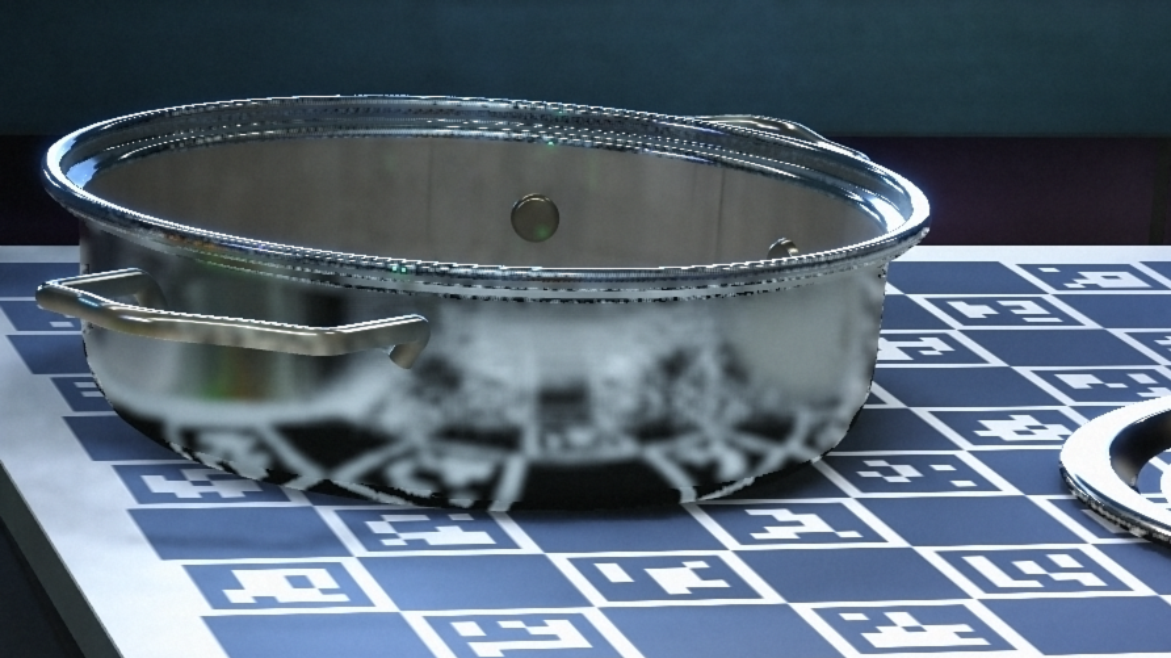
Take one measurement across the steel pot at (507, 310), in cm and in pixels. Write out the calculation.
Actual span ≈ 9.2 cm
Edge pixels: (44, 281), (880, 325)
Span in the image = √((880 - 44)² + (325 - 281)²) = 837 px
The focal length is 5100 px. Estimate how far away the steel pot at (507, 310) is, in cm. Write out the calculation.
Depth = focal length · actual span / span in the image = 5100 · 9.2 / 837 = 56.1 cm
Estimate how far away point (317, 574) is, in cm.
51.2
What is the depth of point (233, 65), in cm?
68.5
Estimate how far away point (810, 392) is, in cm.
55.0
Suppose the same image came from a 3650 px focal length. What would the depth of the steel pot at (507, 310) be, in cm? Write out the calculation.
Depth = focal length · actual span / span in the image = 3650 · 9.2 / 837 = 40.1 cm
